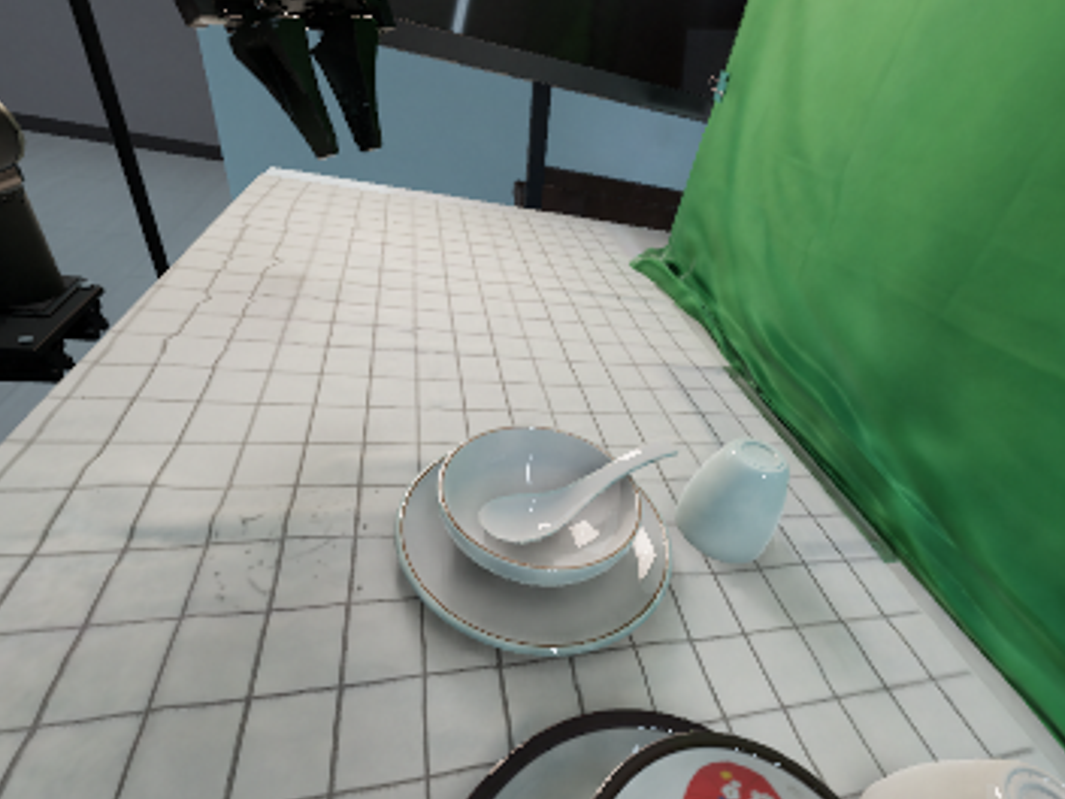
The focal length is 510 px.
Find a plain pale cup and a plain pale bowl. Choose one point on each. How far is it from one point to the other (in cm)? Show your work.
Plain pale cup: pixel (724, 497), depth ≈ 34.4 cm
Plain pale bowl: pixel (549, 464), depth ≈ 36.4 cm
Gap in the image plane ≈ 12.2 cm
Depth gap = 36.4 − 34.4 = 2.0 cm
Total distance = √(gap in the image plane² + depth gap²) = √(12.2² + 2.0²) = 12.4 cm
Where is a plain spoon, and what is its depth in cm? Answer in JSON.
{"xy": [530, 516], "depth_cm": 33.6}
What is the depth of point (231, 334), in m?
0.453
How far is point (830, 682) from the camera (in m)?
0.309
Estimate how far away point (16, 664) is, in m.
0.228
